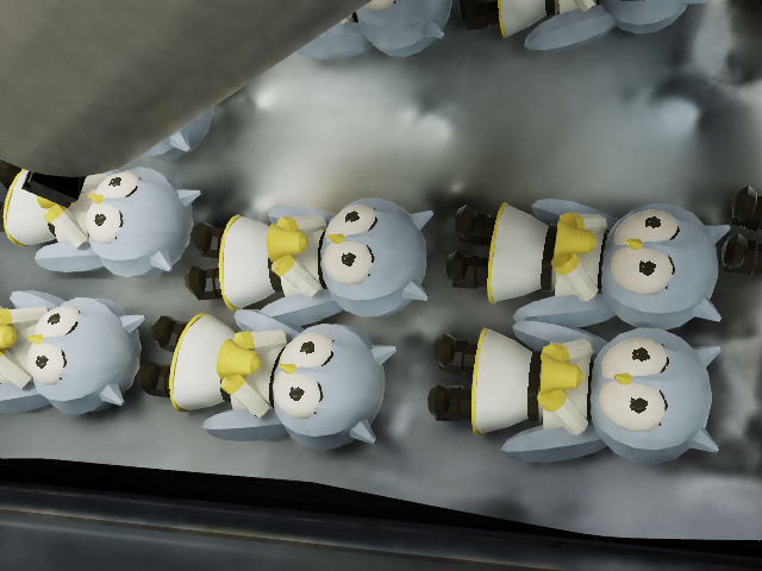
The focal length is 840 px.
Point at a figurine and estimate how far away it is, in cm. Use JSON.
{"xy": [630, 255], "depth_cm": 18.2}
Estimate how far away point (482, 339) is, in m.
0.191
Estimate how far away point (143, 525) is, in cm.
13.0
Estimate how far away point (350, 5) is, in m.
0.077
